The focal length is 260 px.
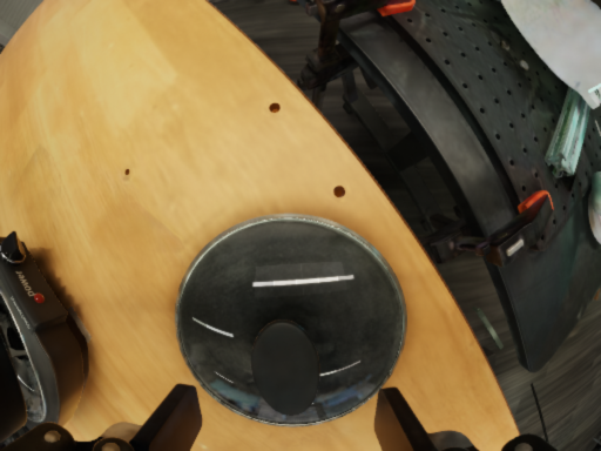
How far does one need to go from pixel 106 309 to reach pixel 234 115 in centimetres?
19.9

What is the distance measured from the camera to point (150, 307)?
0.182 m

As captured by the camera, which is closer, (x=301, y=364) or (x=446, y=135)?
(x=301, y=364)

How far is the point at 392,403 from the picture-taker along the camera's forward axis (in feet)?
0.222

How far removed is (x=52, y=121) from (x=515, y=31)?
0.533m

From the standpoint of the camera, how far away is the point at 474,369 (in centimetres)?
18.1

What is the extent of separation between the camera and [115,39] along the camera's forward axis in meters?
0.184

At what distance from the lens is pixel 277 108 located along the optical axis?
7.51 inches

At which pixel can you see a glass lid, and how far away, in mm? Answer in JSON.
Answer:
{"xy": [269, 288], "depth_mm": 155}

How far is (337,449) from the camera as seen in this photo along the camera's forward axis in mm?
181

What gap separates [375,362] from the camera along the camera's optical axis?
6.34 inches

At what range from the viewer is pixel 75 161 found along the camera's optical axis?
183 mm

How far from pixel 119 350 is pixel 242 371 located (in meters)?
0.131

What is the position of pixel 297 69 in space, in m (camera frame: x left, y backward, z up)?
(0.012, -0.923, 0.616)

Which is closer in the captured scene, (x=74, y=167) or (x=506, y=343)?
(x=74, y=167)

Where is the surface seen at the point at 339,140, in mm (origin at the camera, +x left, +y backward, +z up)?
(-28, -183, 62)

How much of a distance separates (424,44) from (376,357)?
0.251 metres
